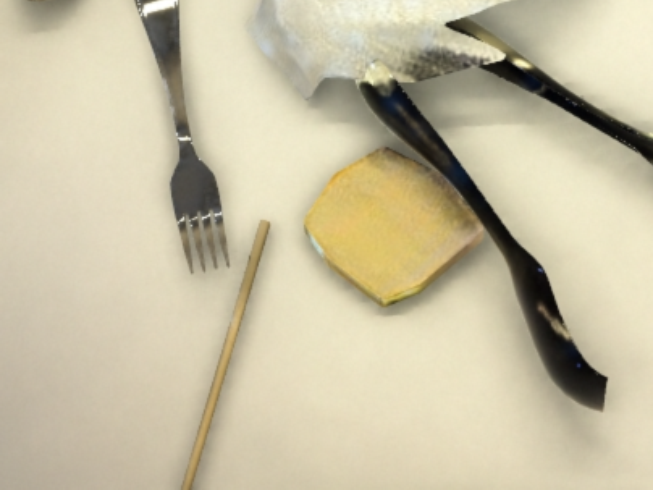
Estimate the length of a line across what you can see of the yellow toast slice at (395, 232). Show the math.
Physical size ≈ 7.3 cm
Edge pixels: (342, 169), (435, 279)
Apparent size = sqrt((435 - 342)^2 + (279 - 169)^2) = 144 px
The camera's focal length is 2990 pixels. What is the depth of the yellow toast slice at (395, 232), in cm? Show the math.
Distance from the camera = focal length * physical size / apparent size = 2990 * 7.3 / 144 = 151.6 cm
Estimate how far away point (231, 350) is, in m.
1.41
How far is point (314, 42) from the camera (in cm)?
145.5
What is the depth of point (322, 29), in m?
1.46
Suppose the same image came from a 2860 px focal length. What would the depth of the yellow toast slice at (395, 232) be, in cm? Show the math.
Distance from the camera = focal length * physical size / apparent size = 2860 * 7.3 / 144 = 145.0 cm
